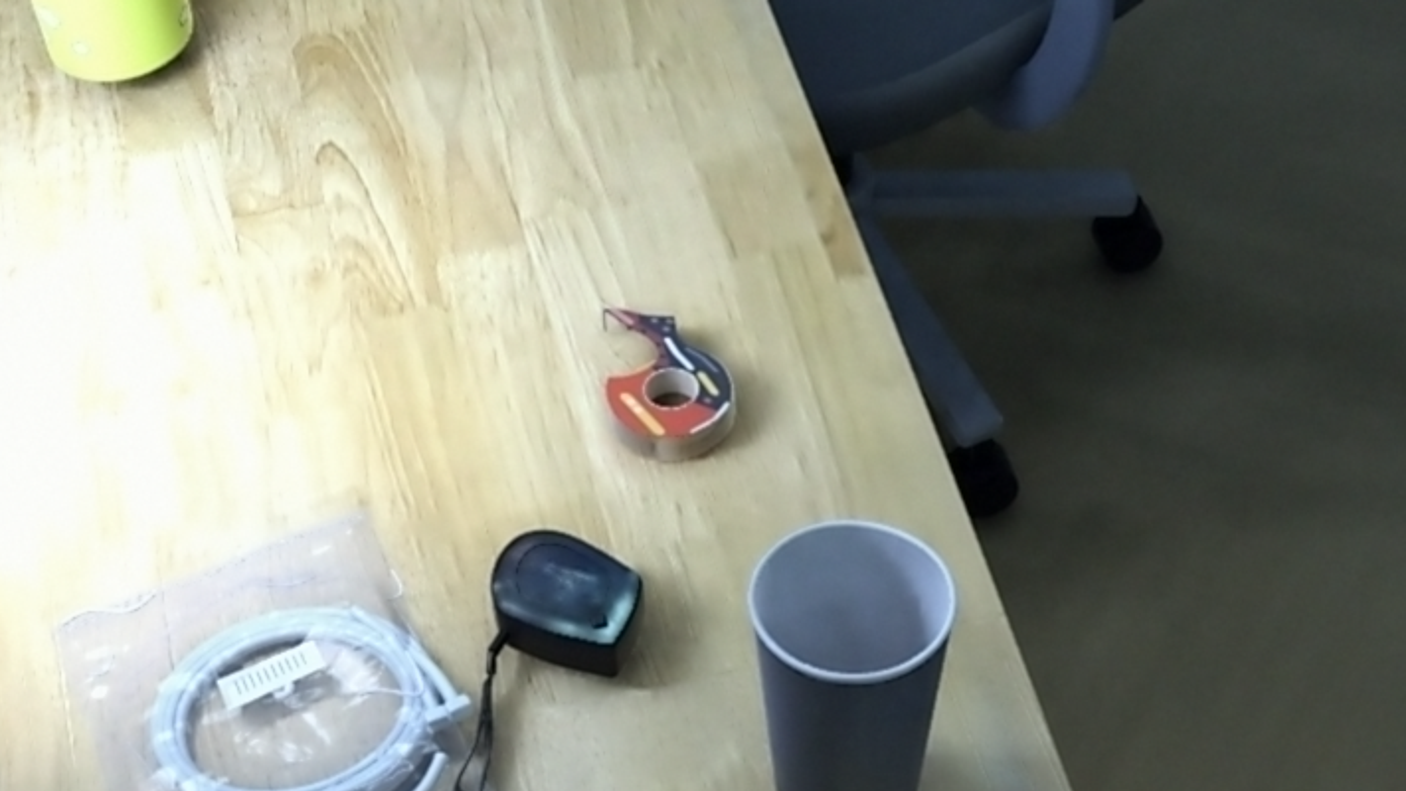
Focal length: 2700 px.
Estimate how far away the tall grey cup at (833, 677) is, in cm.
113.4
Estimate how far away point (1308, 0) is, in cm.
259.7
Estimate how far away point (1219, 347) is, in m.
2.330
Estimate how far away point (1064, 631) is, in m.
2.153
